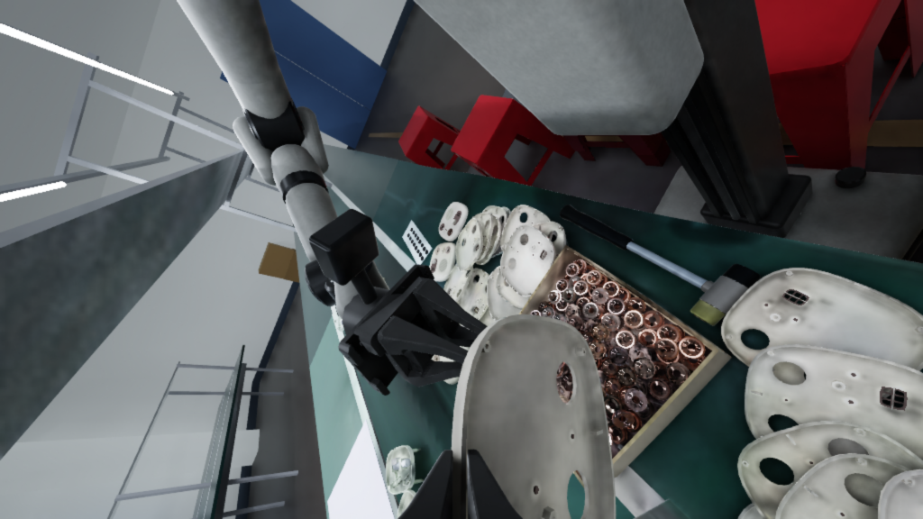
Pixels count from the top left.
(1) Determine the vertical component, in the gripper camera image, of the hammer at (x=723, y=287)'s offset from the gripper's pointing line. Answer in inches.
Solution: 0.6 up
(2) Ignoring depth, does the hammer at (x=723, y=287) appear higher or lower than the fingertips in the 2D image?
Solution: higher
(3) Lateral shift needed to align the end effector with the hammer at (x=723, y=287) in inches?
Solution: 10.7 to the right
